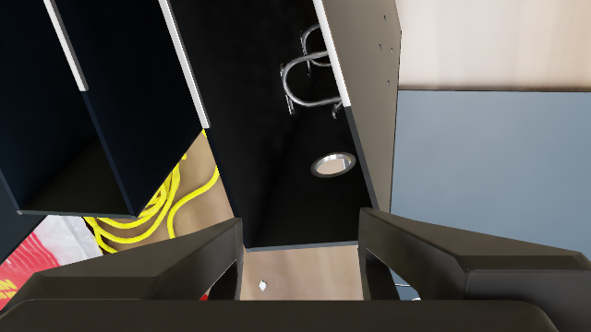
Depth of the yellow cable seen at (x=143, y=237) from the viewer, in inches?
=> about 26.2 in
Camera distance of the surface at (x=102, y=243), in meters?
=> about 0.693 m
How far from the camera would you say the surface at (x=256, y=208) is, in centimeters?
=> about 24.7 cm
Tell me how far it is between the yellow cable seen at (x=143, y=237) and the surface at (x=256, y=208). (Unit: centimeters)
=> about 46.6 cm
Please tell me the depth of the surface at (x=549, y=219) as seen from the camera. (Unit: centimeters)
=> about 52.8 cm
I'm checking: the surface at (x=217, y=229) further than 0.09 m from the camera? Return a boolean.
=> true
